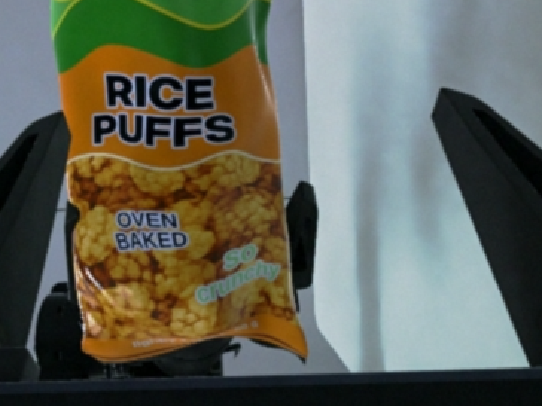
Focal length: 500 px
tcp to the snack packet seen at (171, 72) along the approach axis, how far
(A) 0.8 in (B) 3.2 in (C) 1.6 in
(C) 1.6 in
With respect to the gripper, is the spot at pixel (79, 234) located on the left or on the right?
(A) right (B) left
(B) left
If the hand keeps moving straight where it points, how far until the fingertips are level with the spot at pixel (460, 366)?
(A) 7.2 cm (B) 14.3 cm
(A) 7.2 cm
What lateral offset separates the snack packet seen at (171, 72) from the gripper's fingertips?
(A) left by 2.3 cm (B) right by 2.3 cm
(A) left by 2.3 cm
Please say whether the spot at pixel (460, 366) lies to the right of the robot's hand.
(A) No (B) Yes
(B) Yes
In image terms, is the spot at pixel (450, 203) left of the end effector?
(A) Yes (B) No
(B) No
